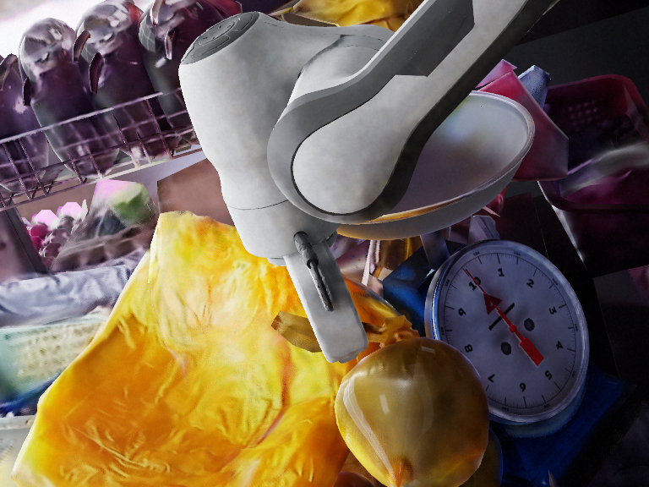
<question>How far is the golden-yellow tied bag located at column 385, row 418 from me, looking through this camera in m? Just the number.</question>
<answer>1.03</answer>
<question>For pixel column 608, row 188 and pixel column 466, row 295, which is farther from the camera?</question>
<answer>pixel column 608, row 188</answer>
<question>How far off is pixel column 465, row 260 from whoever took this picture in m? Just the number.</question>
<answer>1.32</answer>
